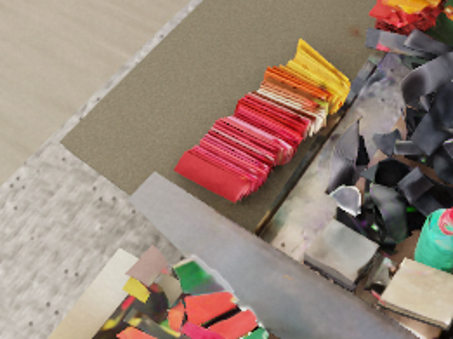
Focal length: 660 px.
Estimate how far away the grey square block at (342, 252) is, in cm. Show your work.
True span ≈ 6.2 cm
Edges: (328, 277), (355, 231)
Span in the image = sqrt((355 - 328)^2 + (277 - 231)^2) = 53 px
Depth = focal length * true span / span in the image = 660 * 6.2 / 53 = 77.2 cm
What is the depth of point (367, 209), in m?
0.787
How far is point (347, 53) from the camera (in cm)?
97.7
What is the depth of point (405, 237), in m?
0.748
